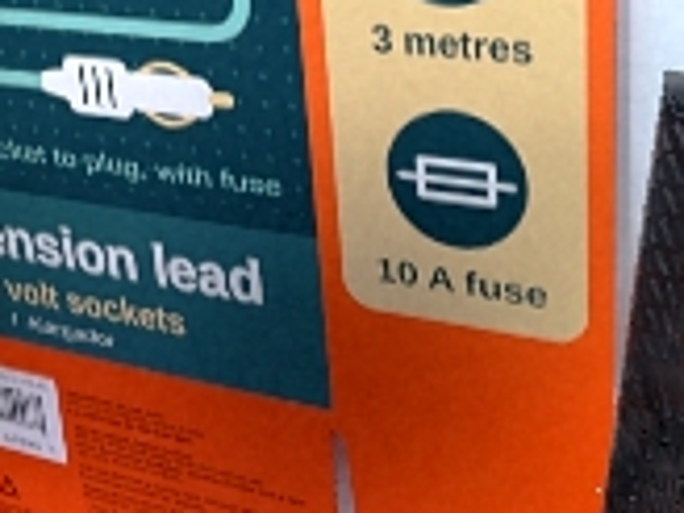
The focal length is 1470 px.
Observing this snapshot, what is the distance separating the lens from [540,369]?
0.802ft

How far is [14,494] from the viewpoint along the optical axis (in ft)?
1.045

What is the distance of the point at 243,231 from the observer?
25.8 centimetres

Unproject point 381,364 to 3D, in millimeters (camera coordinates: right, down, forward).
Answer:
(7, 19, 258)

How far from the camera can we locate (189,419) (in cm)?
28.5

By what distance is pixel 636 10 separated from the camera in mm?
214

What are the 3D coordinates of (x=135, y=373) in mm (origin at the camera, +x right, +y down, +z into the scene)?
(-40, 23, 286)

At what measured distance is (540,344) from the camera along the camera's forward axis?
0.795ft

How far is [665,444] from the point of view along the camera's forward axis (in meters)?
0.117

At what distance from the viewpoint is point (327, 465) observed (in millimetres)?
274

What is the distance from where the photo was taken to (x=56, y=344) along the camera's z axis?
29.3 centimetres

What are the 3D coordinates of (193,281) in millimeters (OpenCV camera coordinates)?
(-27, 5, 269)
